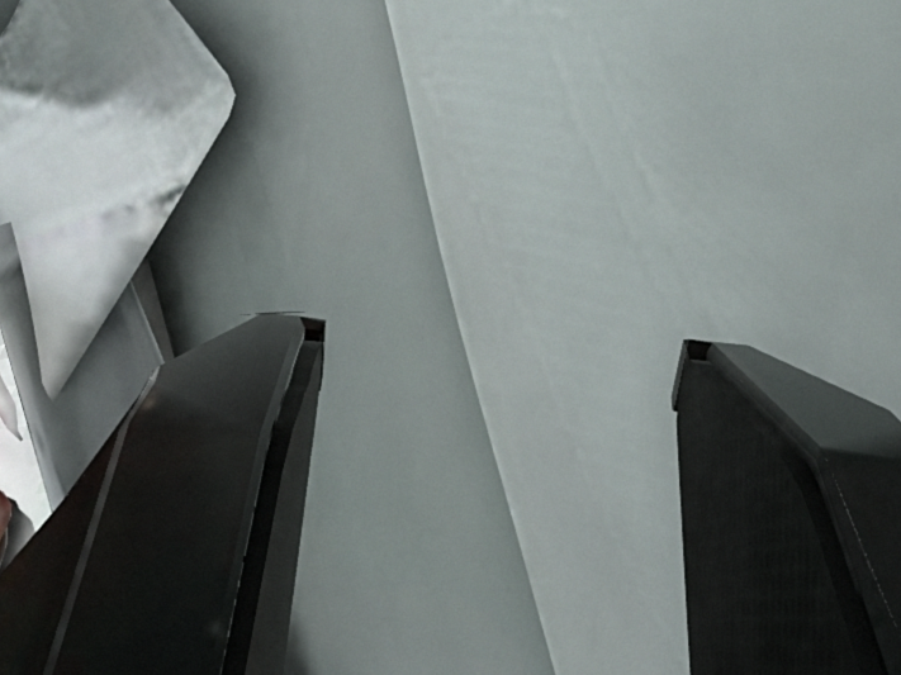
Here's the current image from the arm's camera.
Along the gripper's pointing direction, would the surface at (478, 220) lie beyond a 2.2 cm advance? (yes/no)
yes

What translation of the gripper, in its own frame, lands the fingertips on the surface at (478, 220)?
left: 0.3 cm / down: 2.0 cm / forward: 5.3 cm

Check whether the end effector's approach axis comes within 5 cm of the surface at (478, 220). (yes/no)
yes

